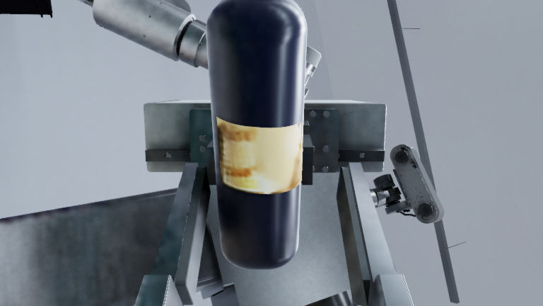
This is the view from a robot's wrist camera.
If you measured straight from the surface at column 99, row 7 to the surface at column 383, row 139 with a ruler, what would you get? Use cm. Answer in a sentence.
In the real scene, the surface at column 99, row 7 and the surface at column 383, row 139 are separated by 36.2 centimeters, point to point.
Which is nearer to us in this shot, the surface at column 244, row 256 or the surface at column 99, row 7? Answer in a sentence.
In the comparison between the surface at column 244, row 256 and the surface at column 99, row 7, the closer to the camera is the surface at column 244, row 256.
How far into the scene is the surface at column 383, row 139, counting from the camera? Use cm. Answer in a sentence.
From the viewpoint of this photo, the surface at column 383, row 139 is 23.1 centimeters away.
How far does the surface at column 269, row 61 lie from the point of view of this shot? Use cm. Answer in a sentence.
The surface at column 269, row 61 is at a depth of 9.2 centimeters.
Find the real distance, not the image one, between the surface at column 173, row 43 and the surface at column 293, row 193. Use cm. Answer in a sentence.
The vector from the surface at column 173, row 43 to the surface at column 293, row 193 has a length of 35.7 centimeters.
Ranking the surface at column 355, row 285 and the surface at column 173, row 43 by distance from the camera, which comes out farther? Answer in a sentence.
Of the two, the surface at column 355, row 285 and the surface at column 173, row 43, the farther is the surface at column 173, row 43.
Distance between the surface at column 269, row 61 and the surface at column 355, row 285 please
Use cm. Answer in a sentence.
In the real scene, the surface at column 269, row 61 and the surface at column 355, row 285 are separated by 6.7 centimeters, point to point.
